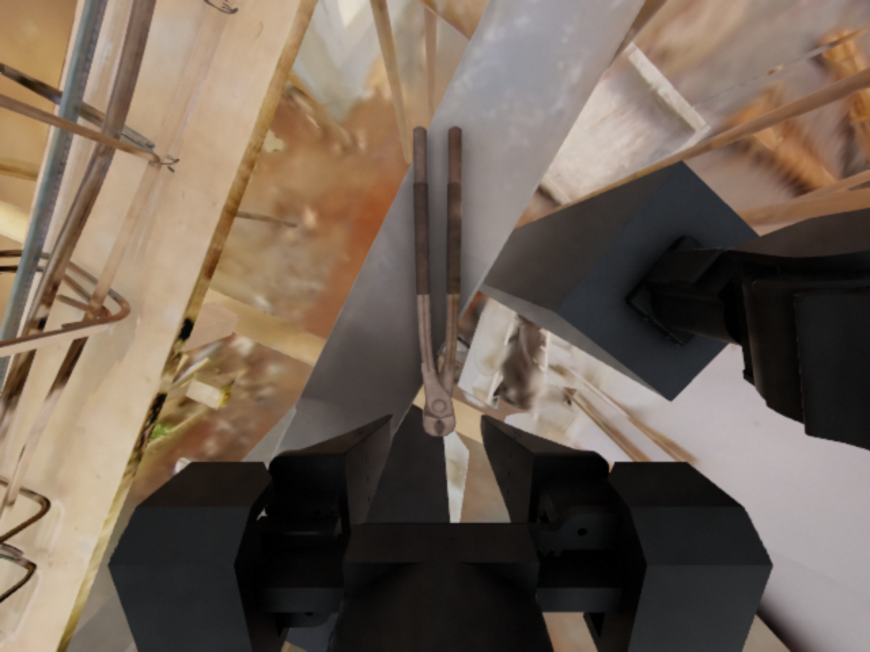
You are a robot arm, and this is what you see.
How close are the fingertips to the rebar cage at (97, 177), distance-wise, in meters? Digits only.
0.376
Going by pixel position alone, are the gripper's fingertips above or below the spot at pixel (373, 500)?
above
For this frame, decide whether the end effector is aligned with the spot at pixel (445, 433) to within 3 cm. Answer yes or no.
no
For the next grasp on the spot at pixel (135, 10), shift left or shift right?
left
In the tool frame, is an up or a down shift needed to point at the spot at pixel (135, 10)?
up
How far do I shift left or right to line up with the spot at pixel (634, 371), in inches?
right 6.8
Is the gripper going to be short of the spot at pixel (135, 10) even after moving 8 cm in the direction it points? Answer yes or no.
yes
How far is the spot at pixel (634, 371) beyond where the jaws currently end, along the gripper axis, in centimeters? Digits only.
6.5
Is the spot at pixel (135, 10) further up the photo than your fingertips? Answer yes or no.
yes
